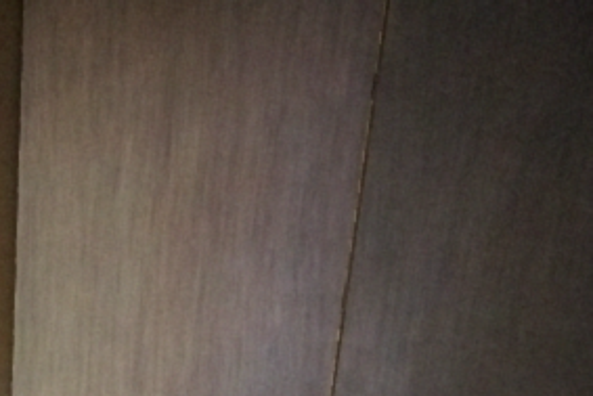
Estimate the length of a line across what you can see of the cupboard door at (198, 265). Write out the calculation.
Actual size ≈ 35.7 cm
Edges: (16, 259), (345, 271)
Size in pixels = √((345 − 16)² + (271 − 259)²) = 329 px
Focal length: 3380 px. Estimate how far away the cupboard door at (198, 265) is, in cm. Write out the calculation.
Distance from the camera = focal length × actual size ÷ size in pixels = 3380 × 35.7 ÷ 329 = 366.8 cm
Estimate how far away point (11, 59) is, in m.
3.419
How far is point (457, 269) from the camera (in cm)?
366.3
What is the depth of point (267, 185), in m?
3.557
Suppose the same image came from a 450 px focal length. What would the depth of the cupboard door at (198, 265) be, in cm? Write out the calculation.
Distance from the camera = focal length × actual size ÷ size in pixels = 450 × 35.7 ÷ 329 = 48.8 cm
